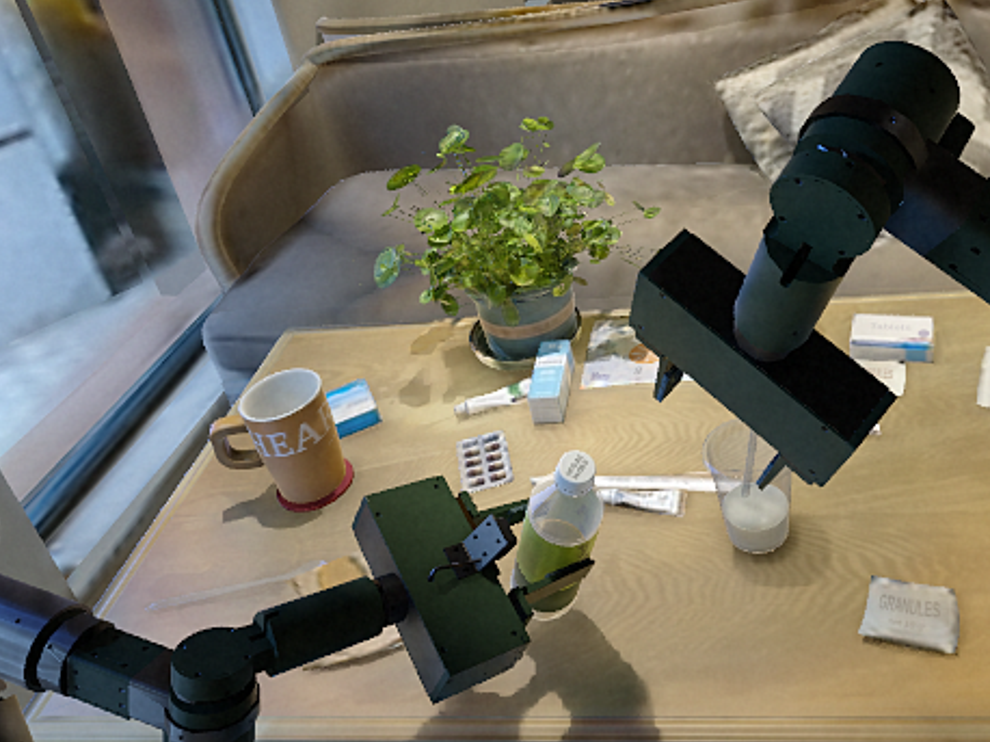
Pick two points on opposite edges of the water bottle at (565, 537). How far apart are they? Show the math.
True size: about 5.9 cm
Edges: (523, 527), (594, 545)
Size in the image = sqrt((594 - 523)^2 + (545 - 527)^2) = 73 px
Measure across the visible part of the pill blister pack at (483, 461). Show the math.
True size: about 5.9 cm
Edges: (458, 467), (509, 456)
Size in the image = sqrt((509 - 458)^2 + (467 - 456)^2) = 52 px
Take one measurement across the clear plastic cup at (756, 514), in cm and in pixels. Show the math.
True size: about 6.3 cm
Edges: (722, 516), (788, 513)
Size in the image = sqrt((788 - 722)^2 + (516 - 513)^2) = 66 px
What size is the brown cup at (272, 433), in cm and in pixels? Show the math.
True size: about 13.9 cm
Edges: (257, 382), (294, 501)
Size in the image = sqrt((294 - 257)^2 + (501 - 382)^2) = 125 px
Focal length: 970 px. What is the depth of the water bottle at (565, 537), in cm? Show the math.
Depth = focal length * true size / size in the image = 970 * 5.9 / 73 = 78.4 cm
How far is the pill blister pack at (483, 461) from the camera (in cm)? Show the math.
Depth = focal length * true size / size in the image = 970 * 5.9 / 52 = 110.1 cm
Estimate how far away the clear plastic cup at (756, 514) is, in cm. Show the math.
Depth = focal length * true size / size in the image = 970 * 6.3 / 66 = 92.6 cm
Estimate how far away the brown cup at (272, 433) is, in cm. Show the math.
Depth = focal length * true size / size in the image = 970 * 13.9 / 125 = 107.9 cm
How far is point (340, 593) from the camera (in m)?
0.686
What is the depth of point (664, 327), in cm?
58.1
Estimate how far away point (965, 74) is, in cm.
187.7
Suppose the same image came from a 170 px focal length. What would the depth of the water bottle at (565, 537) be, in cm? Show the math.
Depth = focal length * true size / size in the image = 170 * 5.9 / 73 = 13.7 cm
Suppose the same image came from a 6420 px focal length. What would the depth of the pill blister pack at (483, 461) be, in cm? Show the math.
Depth = focal length * true size / size in the image = 6420 * 5.9 / 52 = 728.4 cm
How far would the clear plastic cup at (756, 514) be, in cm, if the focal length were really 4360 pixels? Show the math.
Depth = focal length * true size / size in the image = 4360 * 6.3 / 66 = 416.2 cm
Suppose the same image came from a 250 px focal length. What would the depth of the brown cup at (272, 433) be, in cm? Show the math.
Depth = focal length * true size / size in the image = 250 * 13.9 / 125 = 27.8 cm
